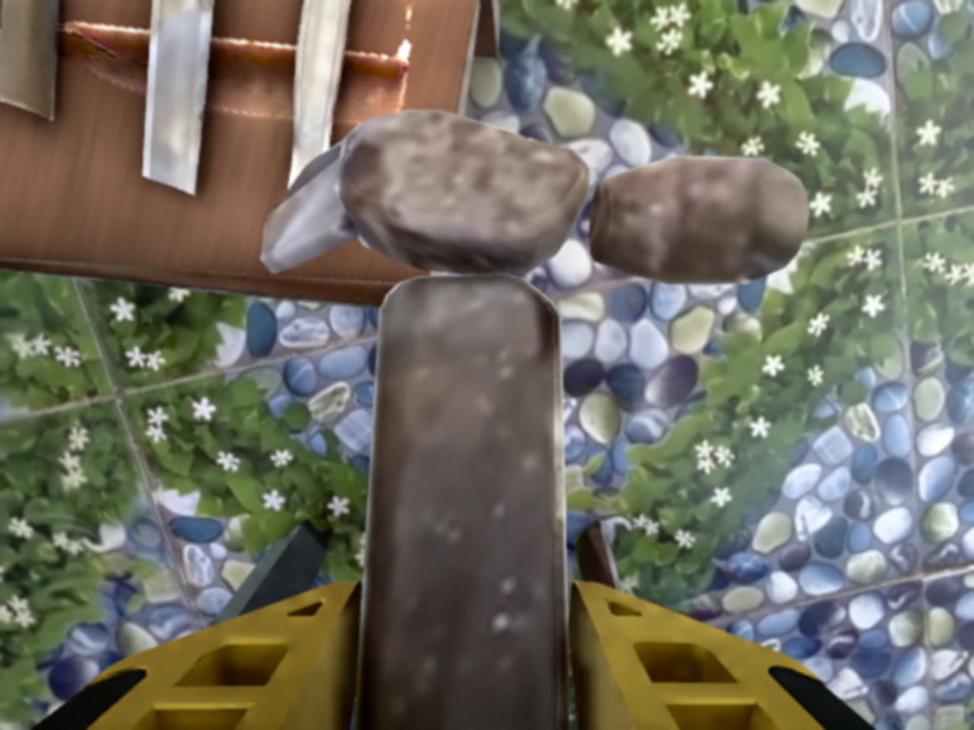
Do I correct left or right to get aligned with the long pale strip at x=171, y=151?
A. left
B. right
A
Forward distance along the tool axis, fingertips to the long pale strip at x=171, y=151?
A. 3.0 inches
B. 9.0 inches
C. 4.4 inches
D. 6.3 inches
D
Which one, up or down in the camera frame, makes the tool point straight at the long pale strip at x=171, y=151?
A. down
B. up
B
